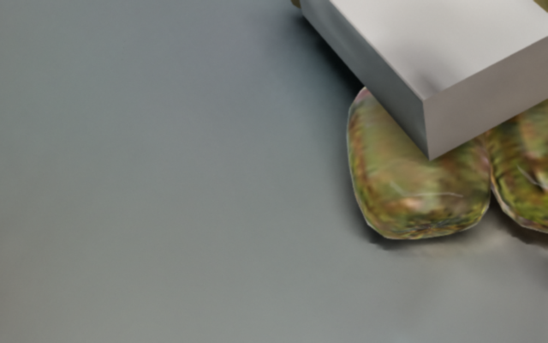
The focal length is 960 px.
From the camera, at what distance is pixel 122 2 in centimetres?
39.7

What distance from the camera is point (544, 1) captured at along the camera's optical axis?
34.8 cm

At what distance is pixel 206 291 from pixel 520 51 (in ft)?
0.416

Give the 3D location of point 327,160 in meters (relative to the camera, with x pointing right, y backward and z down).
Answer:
(0.019, -0.346, -0.004)

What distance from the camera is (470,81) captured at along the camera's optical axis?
293 mm

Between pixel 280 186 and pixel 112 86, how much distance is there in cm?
8.1

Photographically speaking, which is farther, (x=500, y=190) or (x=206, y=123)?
(x=206, y=123)

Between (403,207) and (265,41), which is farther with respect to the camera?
(265,41)

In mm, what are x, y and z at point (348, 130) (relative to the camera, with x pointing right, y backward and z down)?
(26, -333, -14)

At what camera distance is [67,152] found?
0.357 meters

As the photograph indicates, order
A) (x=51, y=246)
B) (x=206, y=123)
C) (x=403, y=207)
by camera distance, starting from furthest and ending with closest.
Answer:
(x=206, y=123) > (x=51, y=246) > (x=403, y=207)

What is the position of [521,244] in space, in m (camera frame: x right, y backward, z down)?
(0.083, -0.321, 0.024)

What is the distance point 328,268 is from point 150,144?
8.4 cm

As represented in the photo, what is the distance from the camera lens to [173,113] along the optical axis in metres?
0.363

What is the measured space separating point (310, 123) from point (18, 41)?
0.414ft

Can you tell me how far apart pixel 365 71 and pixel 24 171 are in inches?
5.12

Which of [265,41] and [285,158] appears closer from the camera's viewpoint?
[285,158]

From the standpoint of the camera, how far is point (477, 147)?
0.317 metres

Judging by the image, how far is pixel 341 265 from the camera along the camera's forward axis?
32.2cm

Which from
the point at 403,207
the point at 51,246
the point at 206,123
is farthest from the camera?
the point at 206,123

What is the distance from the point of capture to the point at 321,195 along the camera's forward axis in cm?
33.8

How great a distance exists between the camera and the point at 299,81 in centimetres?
36.7

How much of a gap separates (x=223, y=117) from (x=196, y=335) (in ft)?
0.287
